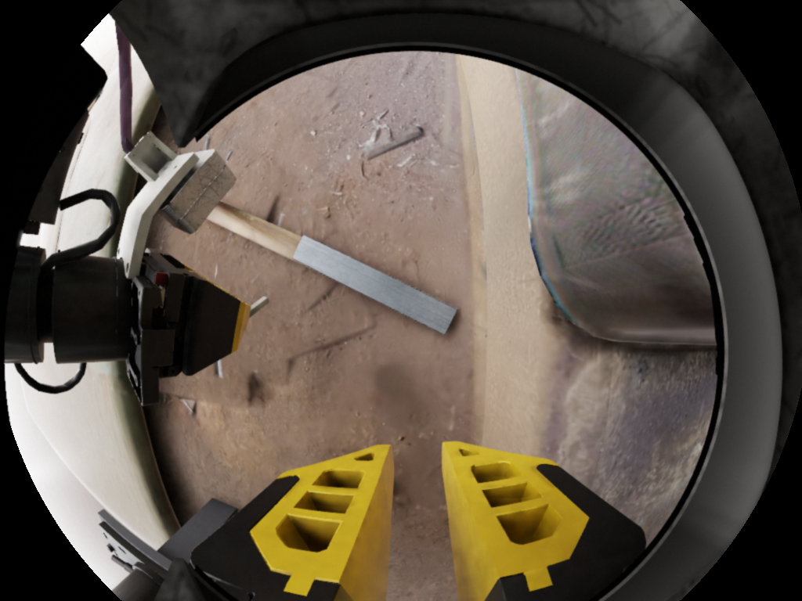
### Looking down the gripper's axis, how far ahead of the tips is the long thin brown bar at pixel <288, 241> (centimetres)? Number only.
17.9

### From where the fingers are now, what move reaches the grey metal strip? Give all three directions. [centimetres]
left by 3.8; up by 2.5; forward by 16.4

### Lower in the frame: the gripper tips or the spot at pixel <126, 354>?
the gripper tips

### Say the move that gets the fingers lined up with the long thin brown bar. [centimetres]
left by 11.5; up by 6.5

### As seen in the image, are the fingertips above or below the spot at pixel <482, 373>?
below

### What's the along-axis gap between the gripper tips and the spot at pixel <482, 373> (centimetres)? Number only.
15.0

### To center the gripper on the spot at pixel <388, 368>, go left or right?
left

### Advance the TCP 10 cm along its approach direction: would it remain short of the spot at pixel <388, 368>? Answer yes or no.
yes

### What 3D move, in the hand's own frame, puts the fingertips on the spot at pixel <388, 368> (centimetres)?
left by 2.0; down by 4.7; forward by 15.3

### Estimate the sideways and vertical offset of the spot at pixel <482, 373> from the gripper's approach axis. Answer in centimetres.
right by 6.5; down by 5.1

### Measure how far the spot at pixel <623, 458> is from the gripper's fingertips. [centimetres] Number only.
11.5

